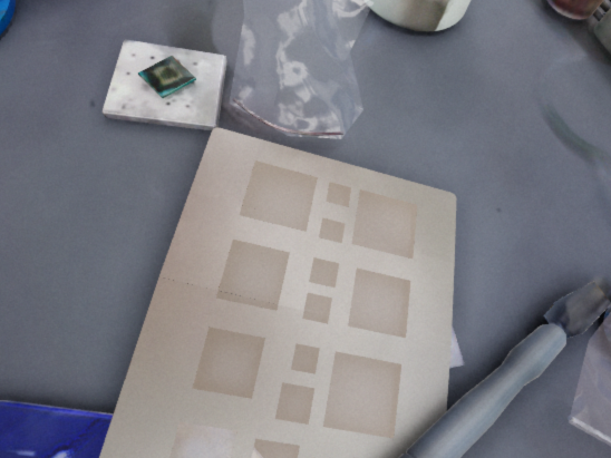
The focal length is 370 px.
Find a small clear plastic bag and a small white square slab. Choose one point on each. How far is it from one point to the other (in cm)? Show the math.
Small clear plastic bag: at (309, 36), depth ≈ 10.6 cm
Small white square slab: at (209, 90), depth ≈ 12.3 cm
Difference across the image ≈ 3.5 cm
Depth difference = 12.3 - 10.6 = 1.7 cm
Total distance = √(difference across the image² + depth difference²) = √(3.5² + 1.7²) = 3.9 cm
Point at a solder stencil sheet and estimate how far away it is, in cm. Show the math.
Pixel: (199, 385)
Edges: (146, 315), (447, 399)
Size in pixels = √((447 - 146)² + (399 - 315)²) = 313 px
Real size ≈ 8.2 cm
Distance from the camera = focal length × real size / size in pixels = 370 × 8.2 / 313 = 9.7 cm
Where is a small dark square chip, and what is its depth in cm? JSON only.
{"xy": [170, 68], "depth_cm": 12.2}
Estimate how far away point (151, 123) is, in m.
0.119
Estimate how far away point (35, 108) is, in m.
0.115
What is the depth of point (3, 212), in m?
0.103
